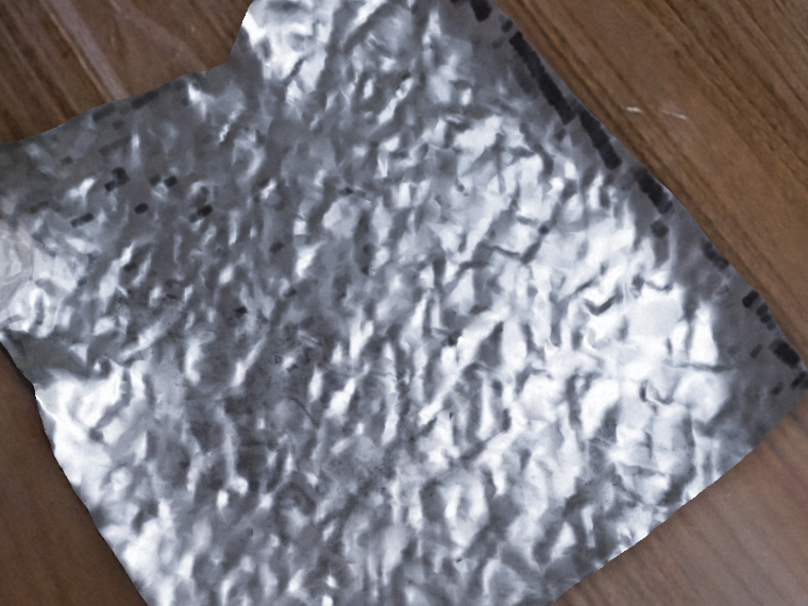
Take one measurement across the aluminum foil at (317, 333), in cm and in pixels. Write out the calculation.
Physical size ≈ 24.3 cm
Endpoints: (83, 502), (605, 127)
Size in the image = √((605 - 83)² + (502 - 127)²) = 643 px
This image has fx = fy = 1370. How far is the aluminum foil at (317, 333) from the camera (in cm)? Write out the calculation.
Depth = focal length × physical size / size in the image = 1370 × 24.3 / 643 = 51.8 cm
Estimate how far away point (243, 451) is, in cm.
51.1
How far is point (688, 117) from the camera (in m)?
0.535
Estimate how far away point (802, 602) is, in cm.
48.9
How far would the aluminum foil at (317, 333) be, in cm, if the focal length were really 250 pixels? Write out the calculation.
Depth = focal length × physical size / size in the image = 250 × 24.3 / 643 = 9.4 cm
